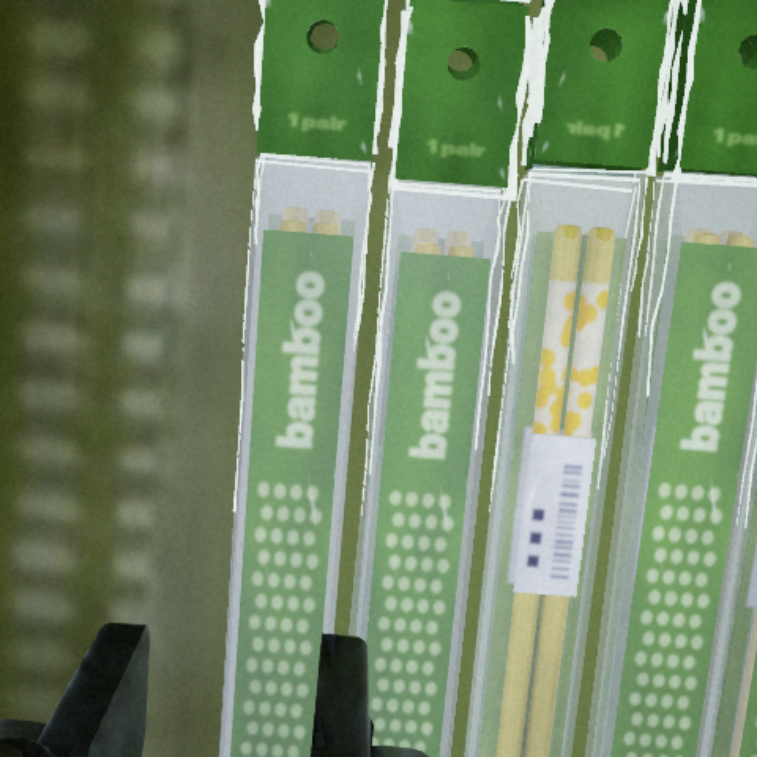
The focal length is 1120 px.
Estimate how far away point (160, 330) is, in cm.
26.0
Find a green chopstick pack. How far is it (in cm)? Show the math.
Pixel: (309, 360)
Edges: (236, 456), (346, 465)
Size in pixels = √((346 − 236)² + (465 − 456)²) = 110 px
Real size ≈ 2.4 cm
Depth = focal length × real size / size in pixels = 1120 × 2.4 / 110 = 24.4 cm
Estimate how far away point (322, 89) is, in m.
0.228
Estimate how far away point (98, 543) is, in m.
0.270
